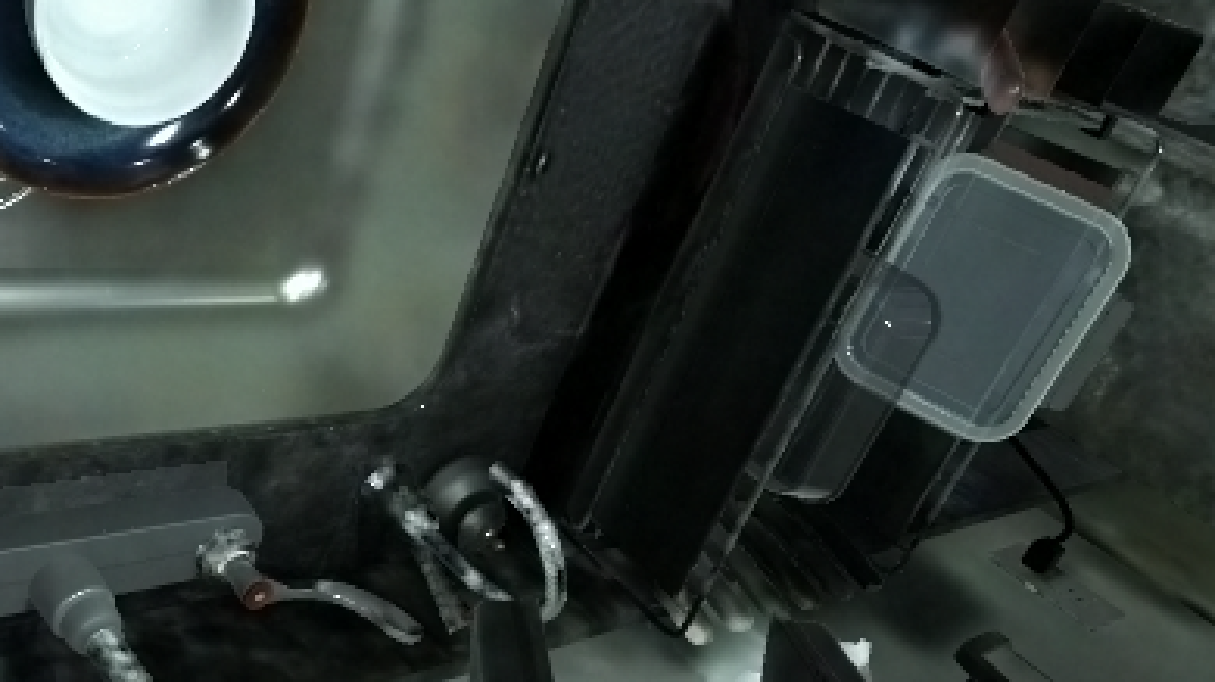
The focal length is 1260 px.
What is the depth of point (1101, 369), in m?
0.984
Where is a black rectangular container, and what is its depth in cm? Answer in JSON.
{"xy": [733, 247], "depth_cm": 75.0}
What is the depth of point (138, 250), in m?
0.769
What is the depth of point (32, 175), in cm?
67.5
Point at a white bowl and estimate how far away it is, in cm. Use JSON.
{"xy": [104, 17], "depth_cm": 65.6}
